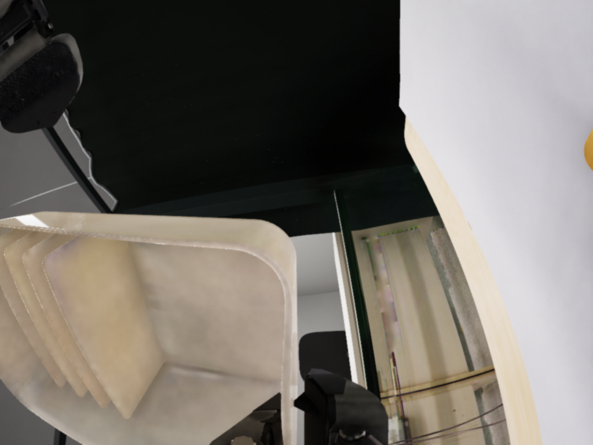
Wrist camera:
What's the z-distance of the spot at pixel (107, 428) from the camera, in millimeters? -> 141 millimeters
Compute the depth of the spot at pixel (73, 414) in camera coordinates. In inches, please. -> 5.6 inches
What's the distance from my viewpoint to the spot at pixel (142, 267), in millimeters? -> 170 millimeters
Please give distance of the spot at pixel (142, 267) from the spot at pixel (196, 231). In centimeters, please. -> 8.4 centimeters
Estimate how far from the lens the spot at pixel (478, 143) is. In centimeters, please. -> 23.7 centimeters
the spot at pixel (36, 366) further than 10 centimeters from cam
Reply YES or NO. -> YES
